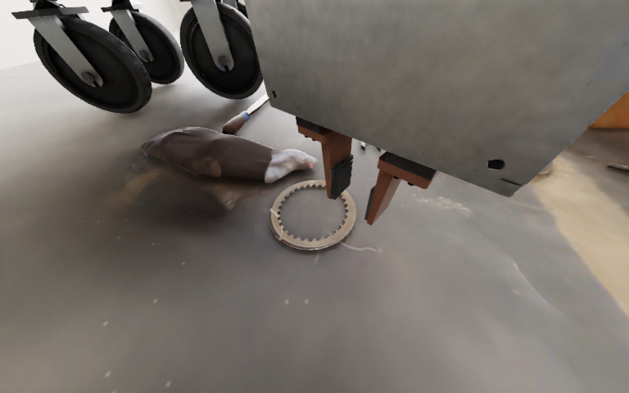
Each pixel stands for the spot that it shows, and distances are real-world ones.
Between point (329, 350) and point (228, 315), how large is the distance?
9.4cm

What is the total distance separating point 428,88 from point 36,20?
0.702 metres

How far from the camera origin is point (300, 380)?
5.26 inches

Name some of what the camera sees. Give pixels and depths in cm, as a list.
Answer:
- dark brown rag (227, 159): 28.7 cm
- toothed clutch plate (339, 233): 20.9 cm

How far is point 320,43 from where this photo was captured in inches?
3.16

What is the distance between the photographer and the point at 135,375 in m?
0.142

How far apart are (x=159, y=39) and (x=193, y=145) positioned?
0.577m

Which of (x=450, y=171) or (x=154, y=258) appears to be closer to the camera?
(x=450, y=171)

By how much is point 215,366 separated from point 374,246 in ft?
0.565

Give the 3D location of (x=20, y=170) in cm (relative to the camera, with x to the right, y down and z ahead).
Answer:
(-57.3, -5.0, 35.5)

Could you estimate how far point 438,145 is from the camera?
70 millimetres

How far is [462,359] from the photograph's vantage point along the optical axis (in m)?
0.135

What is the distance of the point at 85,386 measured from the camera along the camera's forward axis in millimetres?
140

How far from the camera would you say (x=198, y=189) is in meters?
0.281

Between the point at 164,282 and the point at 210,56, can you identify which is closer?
the point at 164,282

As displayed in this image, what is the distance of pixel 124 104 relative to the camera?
1.594ft

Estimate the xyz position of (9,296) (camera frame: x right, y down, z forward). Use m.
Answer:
(-0.319, 0.105, 0.191)

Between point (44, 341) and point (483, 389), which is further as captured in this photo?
point (44, 341)
